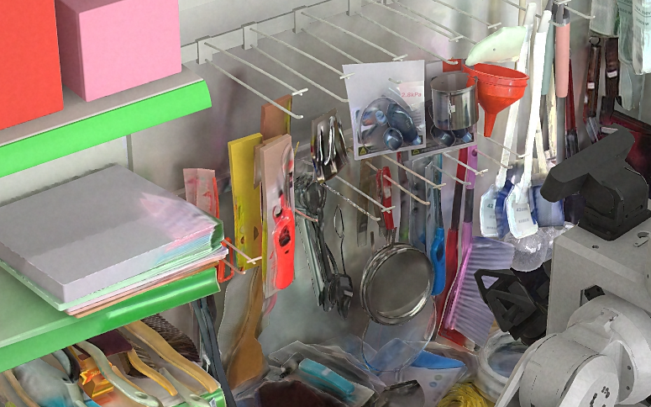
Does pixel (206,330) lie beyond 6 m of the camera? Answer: no
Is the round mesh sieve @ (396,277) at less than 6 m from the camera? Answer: yes
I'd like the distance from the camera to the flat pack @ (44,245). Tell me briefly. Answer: Looks like 2.95 m.
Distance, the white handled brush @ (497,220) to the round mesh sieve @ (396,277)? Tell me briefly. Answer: Straight line: 0.23 m.
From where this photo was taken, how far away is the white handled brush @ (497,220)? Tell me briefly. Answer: Its depth is about 3.51 m.
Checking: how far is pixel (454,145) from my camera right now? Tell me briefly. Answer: Maybe 3.23 m.
